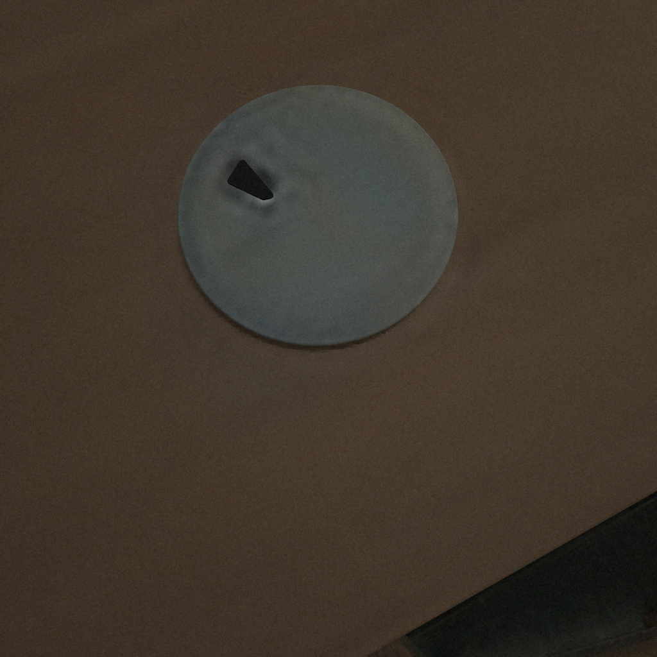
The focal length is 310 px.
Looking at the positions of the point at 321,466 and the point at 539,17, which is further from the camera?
the point at 539,17

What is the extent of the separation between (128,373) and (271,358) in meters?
0.037

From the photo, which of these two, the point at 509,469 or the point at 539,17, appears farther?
the point at 539,17

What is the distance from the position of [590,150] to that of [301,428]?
0.365 ft

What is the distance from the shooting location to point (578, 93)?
0.091 meters

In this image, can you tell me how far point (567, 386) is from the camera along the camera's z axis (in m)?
0.078

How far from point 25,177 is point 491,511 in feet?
0.499

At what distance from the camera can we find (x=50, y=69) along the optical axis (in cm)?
9.4

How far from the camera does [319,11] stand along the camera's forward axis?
9.7 centimetres

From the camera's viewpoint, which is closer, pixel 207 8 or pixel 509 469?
pixel 509 469

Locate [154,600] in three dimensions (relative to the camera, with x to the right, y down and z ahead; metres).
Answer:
(-0.040, 0.062, 0.071)

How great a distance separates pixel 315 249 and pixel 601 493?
3.58 inches

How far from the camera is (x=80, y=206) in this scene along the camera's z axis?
8.7 cm

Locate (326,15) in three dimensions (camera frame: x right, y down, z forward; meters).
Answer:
(-0.001, -0.097, 0.096)

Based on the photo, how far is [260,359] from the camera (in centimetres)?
8.0

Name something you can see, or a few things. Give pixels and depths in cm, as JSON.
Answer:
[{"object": "round cover", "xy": [314, 213], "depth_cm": 8.3}]

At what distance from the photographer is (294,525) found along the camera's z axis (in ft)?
0.242

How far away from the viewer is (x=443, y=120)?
9.0cm
